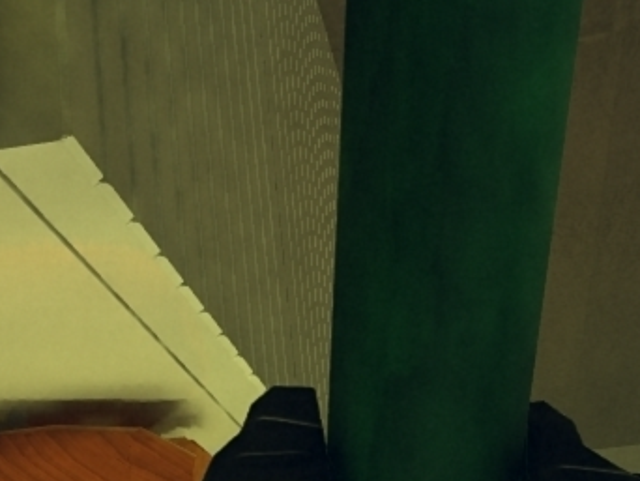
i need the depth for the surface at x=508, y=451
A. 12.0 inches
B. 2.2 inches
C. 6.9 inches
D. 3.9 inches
D
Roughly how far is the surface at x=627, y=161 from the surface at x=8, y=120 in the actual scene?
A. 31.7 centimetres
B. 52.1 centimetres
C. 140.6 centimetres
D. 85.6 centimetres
C
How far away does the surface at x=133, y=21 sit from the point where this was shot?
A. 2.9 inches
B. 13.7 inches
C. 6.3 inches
B
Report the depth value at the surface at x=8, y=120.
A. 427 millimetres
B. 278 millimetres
B
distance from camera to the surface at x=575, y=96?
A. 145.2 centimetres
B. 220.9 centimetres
A
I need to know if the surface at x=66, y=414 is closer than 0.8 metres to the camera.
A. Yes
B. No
A
